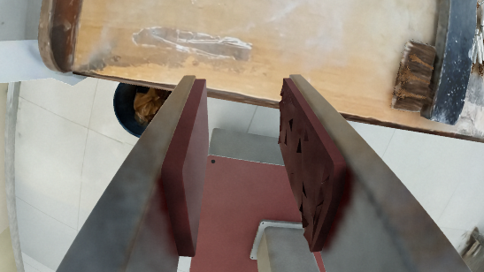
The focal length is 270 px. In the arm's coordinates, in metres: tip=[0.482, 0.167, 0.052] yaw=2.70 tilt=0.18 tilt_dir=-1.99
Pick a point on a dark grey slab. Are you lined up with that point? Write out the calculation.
Dark grey slab: pixel (457, 8)
Going straight down, the gripper lands at: (236, 70)
Gap right in the picture ~ 0.201 m
Gap up in the picture ~ 0.062 m
Picture right, in the arm's axes = (cos(yaw), sin(yaw)) = (cos(2.70), sin(2.70)) = (-0.904, 0.427)
Picture up, in the arm's axes = (-sin(yaw), cos(yaw)) = (-0.427, -0.904)
Move = gap right * picture right + gap up * picture up = 0.201 * (-0.904, 0.427) + 0.062 * (-0.427, -0.904) = (-0.208, 0.030) m
Goal = tip + move = (0.482, 0.167) + (-0.208, 0.030) = (0.274, 0.197) m
Distance to move = sqrt((-0.208)**2 + 0.030**2) = 0.210 m
Lined up (within 0.02 m)? 0.210 >= 0.02, so no
